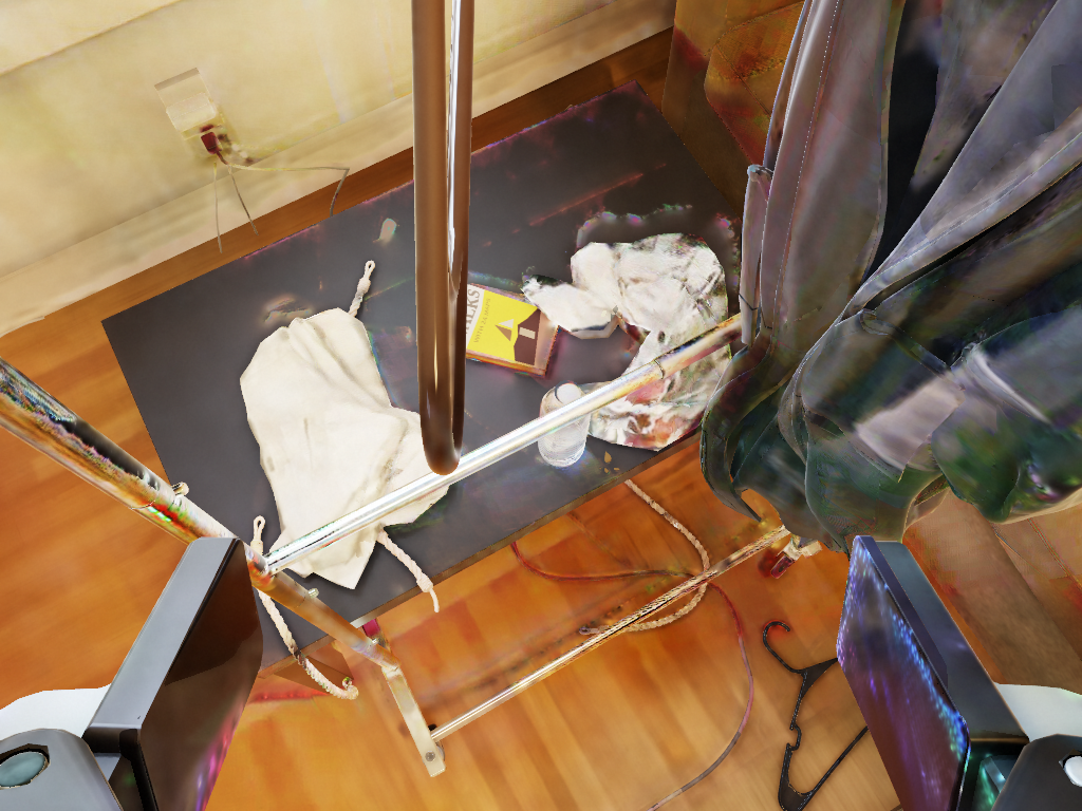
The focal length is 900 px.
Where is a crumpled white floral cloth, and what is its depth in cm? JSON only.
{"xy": [614, 283], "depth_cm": 124.9}
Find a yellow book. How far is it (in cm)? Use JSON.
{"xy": [525, 341], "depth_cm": 125.5}
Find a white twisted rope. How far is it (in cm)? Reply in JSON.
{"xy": [352, 689], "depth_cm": 125.6}
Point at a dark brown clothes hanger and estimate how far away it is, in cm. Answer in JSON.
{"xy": [441, 265], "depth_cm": 16.8}
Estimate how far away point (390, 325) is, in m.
1.286
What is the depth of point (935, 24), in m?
0.626
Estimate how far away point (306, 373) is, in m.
1.205
